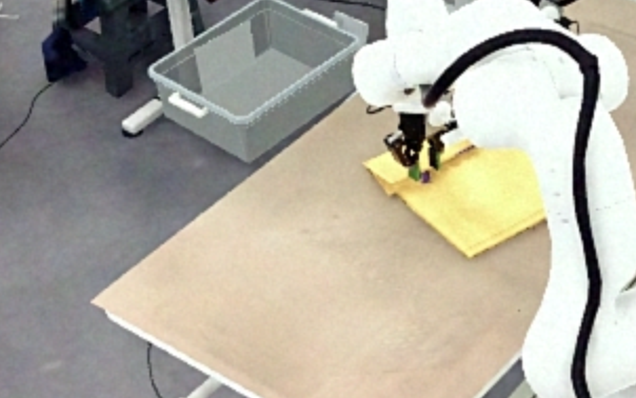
Is distance camera to the box at x=257, y=57 smaller than 8 meters? -> yes
Does the spot at pixel x=544, y=262 lie beyond 5.4 meters of the camera? -> no
How far off is the spot at pixel x=279, y=224 from whoever took this picture? Report lengths in m. Roughly is fine. Just the number. -> 2.6
What's the depth of the spot at pixel x=464, y=396 in this frame? Report lengths in m. Roughly is fine. Just the number. -> 2.2
camera to the spot at pixel x=458, y=243 distance pls
Report lengths in m. Roughly is fine. Just the number. -> 2.5
From this vantage point, how far off is the spot at pixel x=609, y=137? Report lengths in m. Roughly is fine. Just the number. -> 1.9
What distance separates the spot at pixel x=586, y=312 from the camera? Report lengths in m. Roughly is fine. Just the number. -> 1.9
Does the spot at pixel x=62, y=175 sit beyond the 3 meters mark from the camera? -> yes
